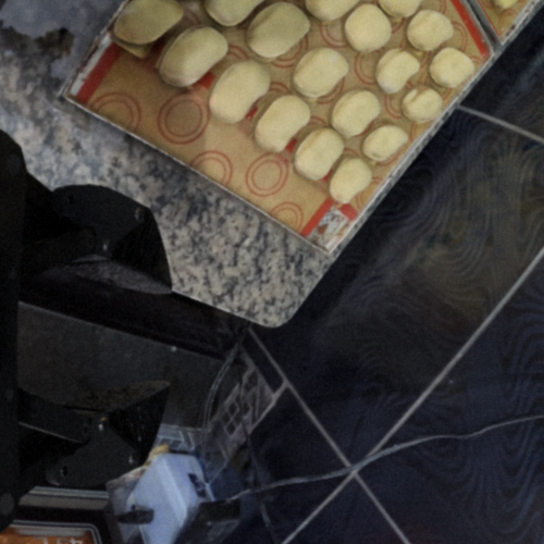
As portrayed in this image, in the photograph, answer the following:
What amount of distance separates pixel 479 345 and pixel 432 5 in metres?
0.385

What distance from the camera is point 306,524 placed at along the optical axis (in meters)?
0.458

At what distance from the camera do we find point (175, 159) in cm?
38.1

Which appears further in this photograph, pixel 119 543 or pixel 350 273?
pixel 350 273

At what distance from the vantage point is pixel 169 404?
1.898 ft

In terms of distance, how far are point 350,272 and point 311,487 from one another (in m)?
0.280

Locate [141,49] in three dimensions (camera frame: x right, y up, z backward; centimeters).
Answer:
(-10.9, 19.1, -32.4)

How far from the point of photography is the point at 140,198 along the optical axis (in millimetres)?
395

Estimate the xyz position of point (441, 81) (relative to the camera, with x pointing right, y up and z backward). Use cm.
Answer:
(18.8, 23.2, -44.9)

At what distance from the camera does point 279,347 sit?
599mm

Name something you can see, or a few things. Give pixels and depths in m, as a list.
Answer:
- black slotted box (213, 520): 0.467 m

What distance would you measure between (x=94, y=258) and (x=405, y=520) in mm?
408

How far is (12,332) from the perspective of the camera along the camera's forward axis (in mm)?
76

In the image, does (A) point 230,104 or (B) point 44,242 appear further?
(A) point 230,104

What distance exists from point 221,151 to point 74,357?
286mm

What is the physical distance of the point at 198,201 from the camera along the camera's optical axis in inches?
16.75

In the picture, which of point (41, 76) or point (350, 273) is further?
point (350, 273)

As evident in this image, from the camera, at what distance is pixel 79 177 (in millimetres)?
357
